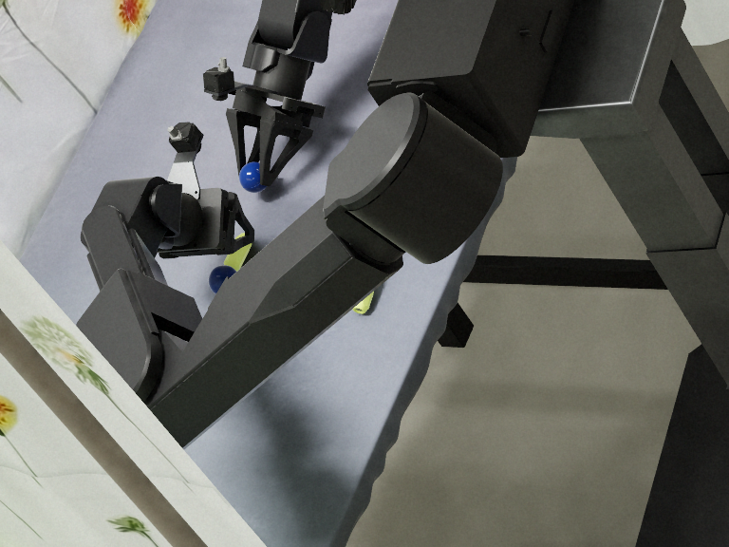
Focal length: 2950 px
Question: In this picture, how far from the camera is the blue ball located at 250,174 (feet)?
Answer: 10.8 feet

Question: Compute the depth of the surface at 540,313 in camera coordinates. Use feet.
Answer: 13.4 feet

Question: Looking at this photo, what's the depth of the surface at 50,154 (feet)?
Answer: 11.6 feet

